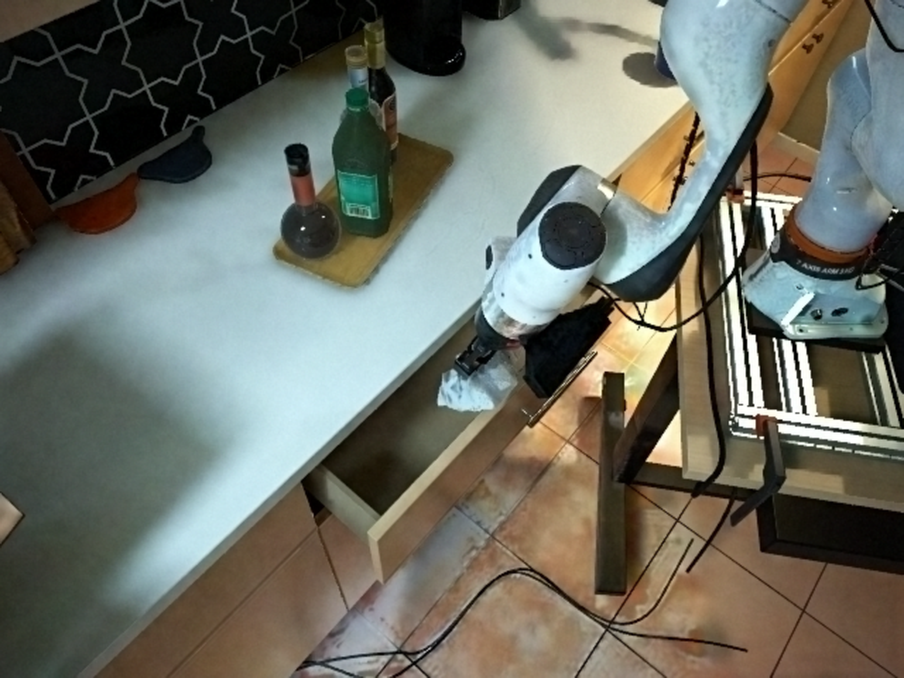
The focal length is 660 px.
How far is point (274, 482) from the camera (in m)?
0.831
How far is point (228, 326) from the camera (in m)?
0.962
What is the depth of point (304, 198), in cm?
94.6
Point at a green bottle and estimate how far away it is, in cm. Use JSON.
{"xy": [358, 171], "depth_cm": 95.2}
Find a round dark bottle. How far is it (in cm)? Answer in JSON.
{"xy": [308, 215], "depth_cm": 97.3}
